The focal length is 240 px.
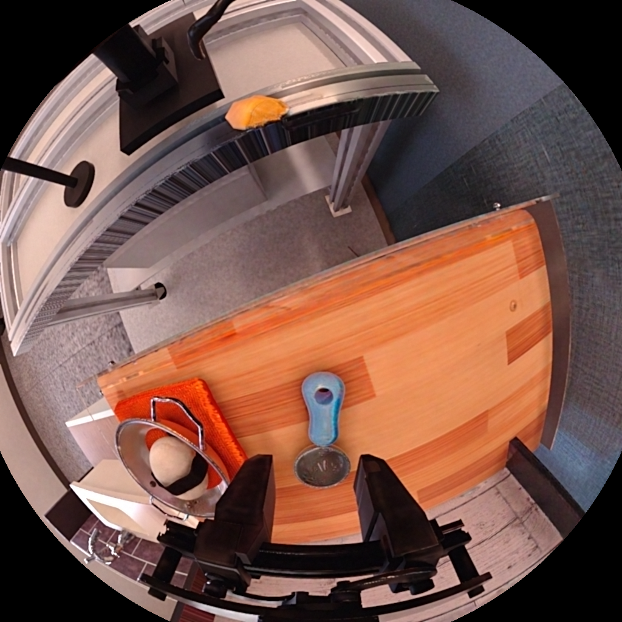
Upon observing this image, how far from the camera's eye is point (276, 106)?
110 mm

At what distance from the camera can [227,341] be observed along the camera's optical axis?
0.443 feet

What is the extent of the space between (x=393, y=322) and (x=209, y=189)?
0.349 meters

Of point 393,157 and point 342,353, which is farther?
point 393,157

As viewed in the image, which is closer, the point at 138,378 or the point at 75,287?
the point at 138,378

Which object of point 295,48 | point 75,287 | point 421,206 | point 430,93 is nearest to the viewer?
point 430,93

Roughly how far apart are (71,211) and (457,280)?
0.403 metres

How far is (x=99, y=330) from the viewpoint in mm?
726

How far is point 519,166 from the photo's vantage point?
14.4cm

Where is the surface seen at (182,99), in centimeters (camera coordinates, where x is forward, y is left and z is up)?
(10.2, 9.3, 15.3)

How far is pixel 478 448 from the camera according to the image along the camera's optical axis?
14.7 centimetres

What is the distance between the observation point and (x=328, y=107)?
0.118 meters

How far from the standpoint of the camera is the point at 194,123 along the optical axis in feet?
0.384

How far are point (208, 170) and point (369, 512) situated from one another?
21.4cm

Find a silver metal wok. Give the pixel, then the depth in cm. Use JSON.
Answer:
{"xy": [141, 472], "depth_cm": 12.4}

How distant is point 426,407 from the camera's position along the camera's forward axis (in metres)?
0.140

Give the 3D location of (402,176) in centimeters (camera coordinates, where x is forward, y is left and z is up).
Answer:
(41.0, -19.1, 28.1)

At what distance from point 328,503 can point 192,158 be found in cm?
28.8
